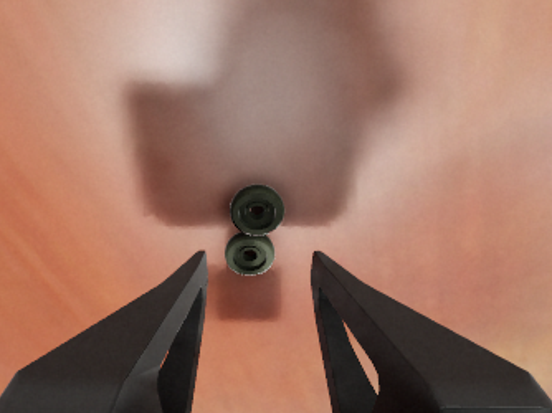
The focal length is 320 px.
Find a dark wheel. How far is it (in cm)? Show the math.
Position in the image: (243, 223)
Edges: (229, 209), (284, 209)
Size in pixels = 284 − 229 = 55 px
Actual size ≈ 2.7 cm
Depth = focal length × actual size / size in pixels = 320 × 2.7 / 55 = 15.7 cm
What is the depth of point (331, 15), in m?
0.12
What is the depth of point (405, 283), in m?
0.20
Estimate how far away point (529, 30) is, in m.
0.13
